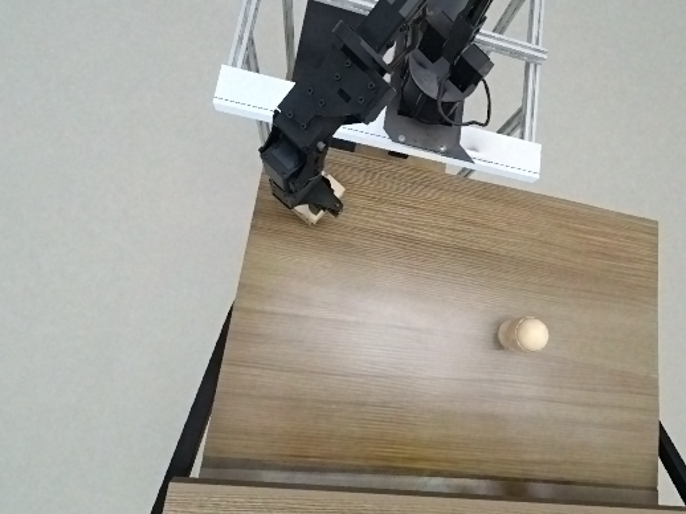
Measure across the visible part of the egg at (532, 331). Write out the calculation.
True size ~ 4.1 cm
Edge pixels: (532, 318), (532, 350)
Size in the image = 350 - 318 = 32 px
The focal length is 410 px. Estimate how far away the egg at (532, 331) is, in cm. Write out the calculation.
Distance = focal length * true size / size in the image = 410 * 4.1 / 32 = 52.5 cm
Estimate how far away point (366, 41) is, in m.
0.291
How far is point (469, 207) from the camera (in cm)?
60.7
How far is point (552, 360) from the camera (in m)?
0.595
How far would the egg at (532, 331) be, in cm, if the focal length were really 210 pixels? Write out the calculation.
Distance = focal length * true size / size in the image = 210 * 4.1 / 32 = 26.9 cm
